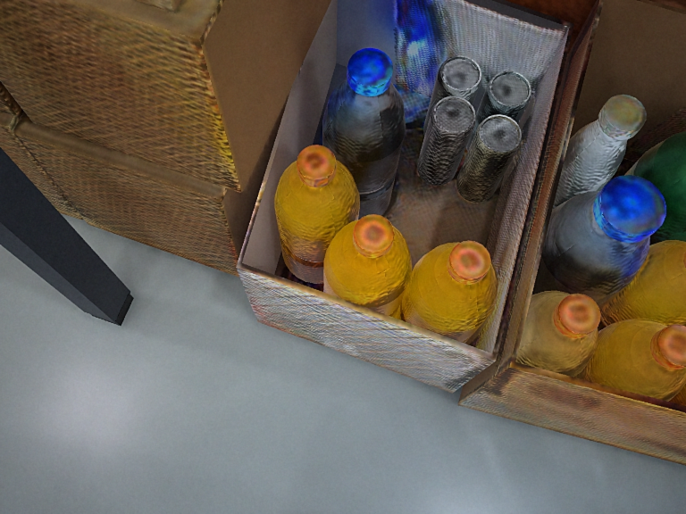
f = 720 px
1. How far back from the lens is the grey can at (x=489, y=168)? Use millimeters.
roughly 836 millimetres
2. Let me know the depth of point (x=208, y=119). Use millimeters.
roughly 552 millimetres
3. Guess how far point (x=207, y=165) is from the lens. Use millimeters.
roughly 639 millimetres
